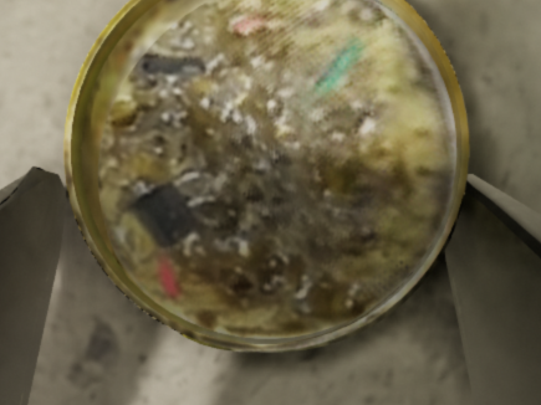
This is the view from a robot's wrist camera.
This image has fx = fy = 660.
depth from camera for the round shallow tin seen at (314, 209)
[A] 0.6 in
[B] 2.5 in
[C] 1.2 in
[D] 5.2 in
[D]
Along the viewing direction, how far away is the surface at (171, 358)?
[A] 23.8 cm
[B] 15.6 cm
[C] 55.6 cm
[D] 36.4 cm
[B]
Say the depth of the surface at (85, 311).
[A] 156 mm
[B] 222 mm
[A]
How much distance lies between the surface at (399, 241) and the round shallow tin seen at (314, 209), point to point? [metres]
0.018 m.
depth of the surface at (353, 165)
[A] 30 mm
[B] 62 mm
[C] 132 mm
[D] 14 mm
[C]
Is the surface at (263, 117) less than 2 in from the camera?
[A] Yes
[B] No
[B]
